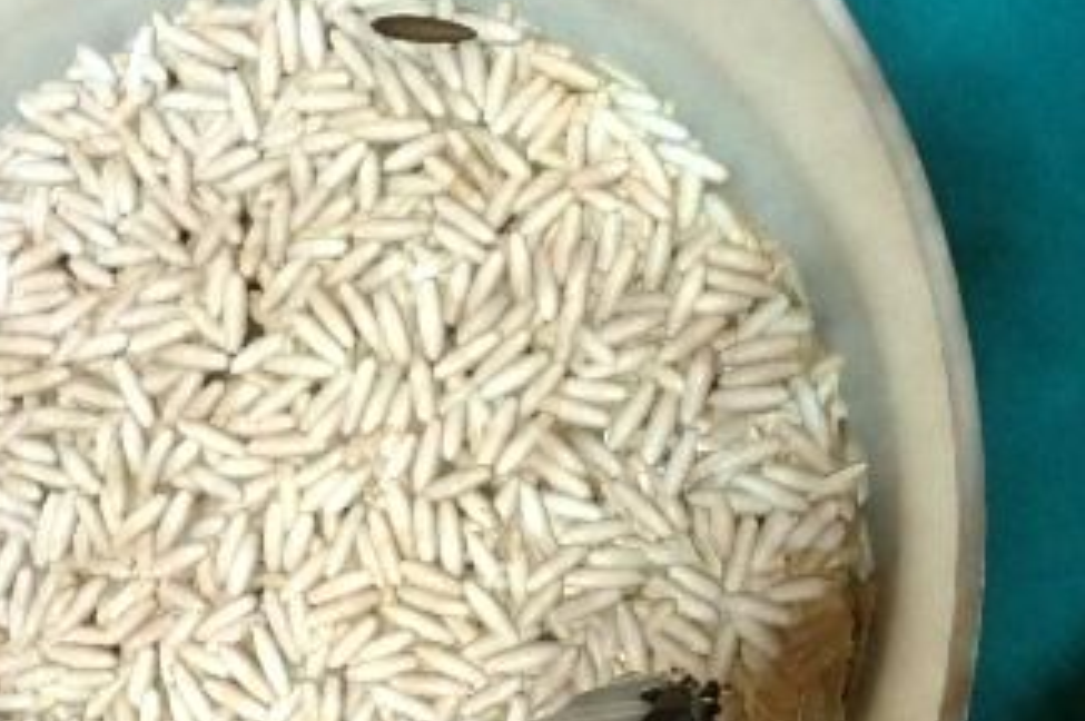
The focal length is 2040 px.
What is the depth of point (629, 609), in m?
0.16
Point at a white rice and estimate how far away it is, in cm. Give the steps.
Location: (78, 308)
Opposite edges: (88, 44), (88, 430)
Span in the image = 430 - 44 = 386 px
Real span ≈ 3.3 cm
Distance = focal length * real span / span in the image = 2040 * 3.3 / 386 = 17.4 cm
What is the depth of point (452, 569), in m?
0.16
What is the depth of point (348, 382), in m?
0.16
